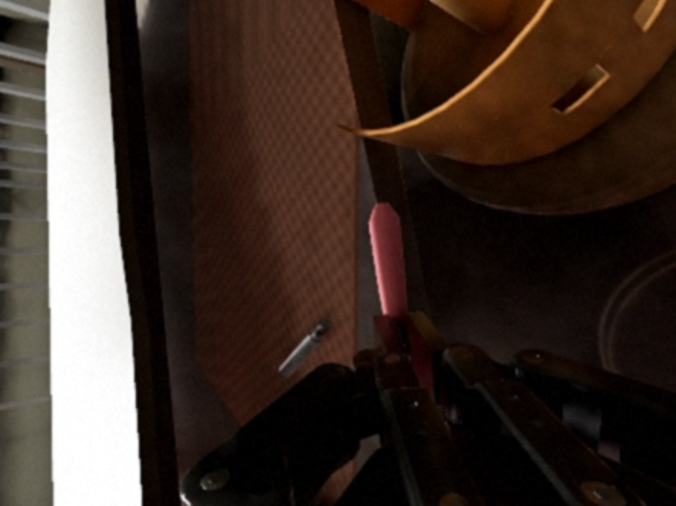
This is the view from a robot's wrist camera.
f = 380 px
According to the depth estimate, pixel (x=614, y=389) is 10 cm from the camera.
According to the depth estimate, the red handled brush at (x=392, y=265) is 17 cm from the camera.
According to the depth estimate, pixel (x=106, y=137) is 23 cm from the camera.
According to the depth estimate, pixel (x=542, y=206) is 31 cm from the camera.
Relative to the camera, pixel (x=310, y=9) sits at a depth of 30 cm.
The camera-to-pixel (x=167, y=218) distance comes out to 59 cm.
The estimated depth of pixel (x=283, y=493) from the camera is 7 cm.
